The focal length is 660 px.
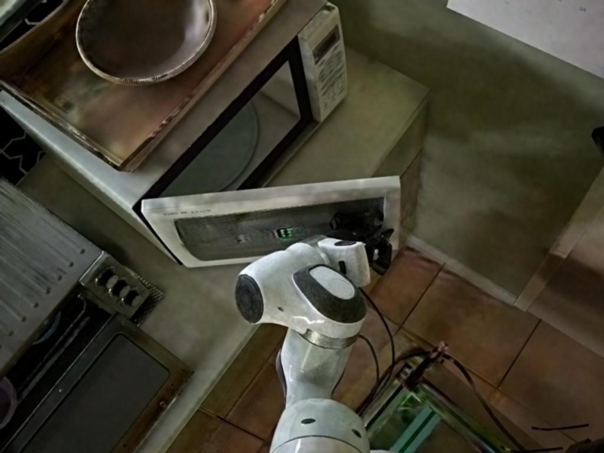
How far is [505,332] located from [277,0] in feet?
4.704

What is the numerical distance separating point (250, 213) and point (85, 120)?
34.3cm

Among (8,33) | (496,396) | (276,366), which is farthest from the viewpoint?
(496,396)

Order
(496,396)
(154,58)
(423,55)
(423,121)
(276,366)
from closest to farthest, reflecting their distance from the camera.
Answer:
(276,366) < (154,58) < (423,55) < (423,121) < (496,396)

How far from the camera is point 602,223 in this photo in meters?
1.454

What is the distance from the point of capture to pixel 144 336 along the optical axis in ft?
4.083

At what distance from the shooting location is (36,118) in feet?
3.865

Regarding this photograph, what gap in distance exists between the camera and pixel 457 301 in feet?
7.252

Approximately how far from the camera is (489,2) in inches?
43.16

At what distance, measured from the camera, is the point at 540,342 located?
2128 millimetres

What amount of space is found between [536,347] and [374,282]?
56.4 centimetres

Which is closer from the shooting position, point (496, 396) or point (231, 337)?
point (231, 337)

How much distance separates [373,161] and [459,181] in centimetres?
42.2

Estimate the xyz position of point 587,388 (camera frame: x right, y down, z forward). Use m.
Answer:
(0.890, 0.505, 2.058)

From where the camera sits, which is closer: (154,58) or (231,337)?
(154,58)

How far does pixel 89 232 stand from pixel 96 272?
33.6 centimetres

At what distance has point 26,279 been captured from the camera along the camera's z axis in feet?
3.647

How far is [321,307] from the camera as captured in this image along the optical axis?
0.864m

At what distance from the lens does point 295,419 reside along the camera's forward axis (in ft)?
2.274

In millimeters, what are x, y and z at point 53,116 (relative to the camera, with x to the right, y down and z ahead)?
(-431, -191, 1146)

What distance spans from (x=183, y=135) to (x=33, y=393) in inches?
22.01

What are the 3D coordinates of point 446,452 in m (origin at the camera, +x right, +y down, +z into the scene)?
(0.288, 0.449, 1.309)

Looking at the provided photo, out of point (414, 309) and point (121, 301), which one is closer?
point (121, 301)
